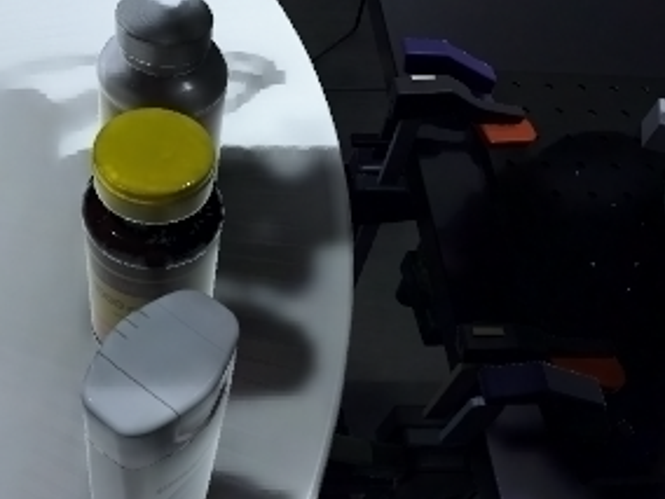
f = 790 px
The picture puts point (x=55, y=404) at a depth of 30.5 cm.
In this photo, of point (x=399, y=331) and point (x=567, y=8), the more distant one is point (x=399, y=331).
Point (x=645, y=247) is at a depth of 52.3 cm.
